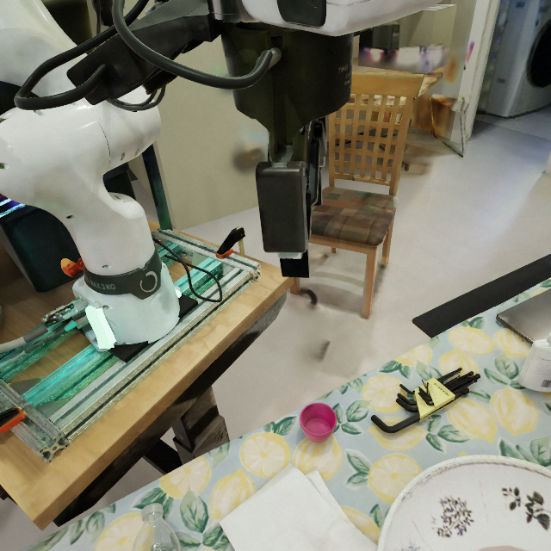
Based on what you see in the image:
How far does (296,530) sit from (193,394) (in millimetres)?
293

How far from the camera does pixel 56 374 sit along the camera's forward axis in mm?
676

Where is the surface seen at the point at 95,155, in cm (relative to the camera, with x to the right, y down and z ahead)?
(-22.8, -15.2, 52.8)

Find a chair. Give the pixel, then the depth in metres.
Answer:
(353, 214), 1.832 metres

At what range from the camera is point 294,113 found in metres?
0.243

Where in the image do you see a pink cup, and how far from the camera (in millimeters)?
[314,425], 685 millimeters

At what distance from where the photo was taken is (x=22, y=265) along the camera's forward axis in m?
0.873

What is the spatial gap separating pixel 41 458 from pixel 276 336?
4.455 feet

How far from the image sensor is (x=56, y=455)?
23.77 inches

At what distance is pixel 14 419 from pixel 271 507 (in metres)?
0.385

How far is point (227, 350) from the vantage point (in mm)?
806

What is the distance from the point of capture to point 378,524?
22.23 inches

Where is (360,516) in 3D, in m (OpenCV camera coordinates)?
(0.116, 0.330, 0.575)

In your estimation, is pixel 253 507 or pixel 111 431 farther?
pixel 111 431

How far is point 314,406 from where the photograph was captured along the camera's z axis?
68.7 cm

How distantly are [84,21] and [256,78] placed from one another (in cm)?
86.1

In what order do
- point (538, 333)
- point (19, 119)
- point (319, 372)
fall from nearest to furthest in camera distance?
1. point (19, 119)
2. point (538, 333)
3. point (319, 372)

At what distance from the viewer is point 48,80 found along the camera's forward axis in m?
0.537

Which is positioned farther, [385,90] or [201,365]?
[385,90]
